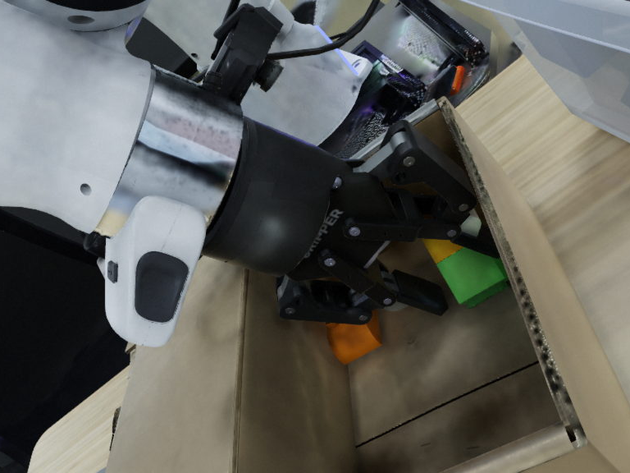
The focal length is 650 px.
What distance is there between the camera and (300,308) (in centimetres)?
39.0

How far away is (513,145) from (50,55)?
34.1 cm

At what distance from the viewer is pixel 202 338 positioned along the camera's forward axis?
40.6cm

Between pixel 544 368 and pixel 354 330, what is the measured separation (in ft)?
0.709

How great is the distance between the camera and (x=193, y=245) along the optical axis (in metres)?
0.292

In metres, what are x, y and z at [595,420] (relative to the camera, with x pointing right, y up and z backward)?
(0.099, -0.065, -0.232)

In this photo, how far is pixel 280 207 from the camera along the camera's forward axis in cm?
31.1

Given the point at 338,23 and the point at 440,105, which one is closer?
the point at 440,105

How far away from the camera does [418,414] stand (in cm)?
38.8

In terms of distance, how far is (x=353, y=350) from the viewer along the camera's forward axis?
1.454 feet

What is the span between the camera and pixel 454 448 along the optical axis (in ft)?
1.171

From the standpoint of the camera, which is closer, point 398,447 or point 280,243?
point 280,243

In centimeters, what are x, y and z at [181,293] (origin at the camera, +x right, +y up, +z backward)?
(-6.1, -2.6, -29.4)

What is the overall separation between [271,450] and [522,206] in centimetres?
19.7

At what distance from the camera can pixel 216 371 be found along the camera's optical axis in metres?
0.368

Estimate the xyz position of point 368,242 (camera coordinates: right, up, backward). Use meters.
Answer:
(0.030, -0.003, -0.362)

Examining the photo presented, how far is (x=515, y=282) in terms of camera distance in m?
0.264

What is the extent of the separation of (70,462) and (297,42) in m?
0.494

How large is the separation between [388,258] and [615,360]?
6.68 inches

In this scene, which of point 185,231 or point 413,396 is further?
point 413,396

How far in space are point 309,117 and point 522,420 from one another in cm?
45.8

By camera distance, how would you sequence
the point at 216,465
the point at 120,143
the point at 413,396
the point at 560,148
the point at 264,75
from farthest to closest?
the point at 560,148, the point at 413,396, the point at 264,75, the point at 216,465, the point at 120,143

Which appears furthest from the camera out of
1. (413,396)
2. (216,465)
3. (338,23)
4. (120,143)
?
(338,23)
